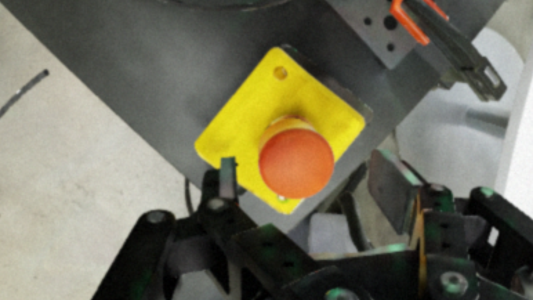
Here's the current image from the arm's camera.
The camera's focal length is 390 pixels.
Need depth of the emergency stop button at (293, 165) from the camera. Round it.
roughly 18 centimetres
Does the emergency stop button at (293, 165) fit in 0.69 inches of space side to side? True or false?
false
